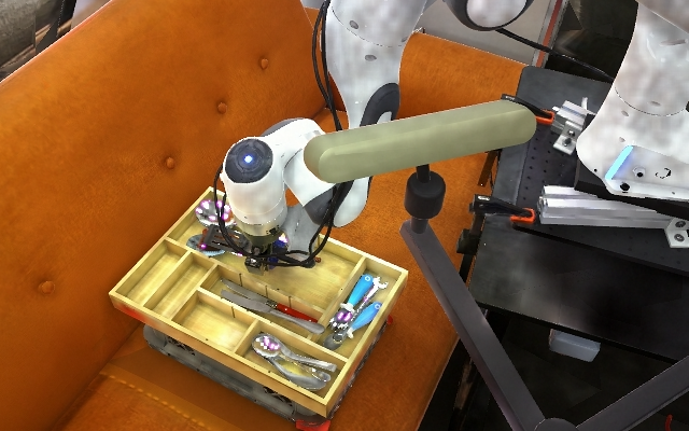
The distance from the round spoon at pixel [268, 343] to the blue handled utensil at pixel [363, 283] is 204 millimetres.
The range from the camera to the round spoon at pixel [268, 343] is 1197 millimetres.
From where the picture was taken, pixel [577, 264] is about 1118 millimetres away.
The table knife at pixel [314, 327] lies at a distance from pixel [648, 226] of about 578 millimetres.
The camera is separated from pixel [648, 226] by 1152 millimetres.
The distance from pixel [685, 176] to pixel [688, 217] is 68 millimetres.
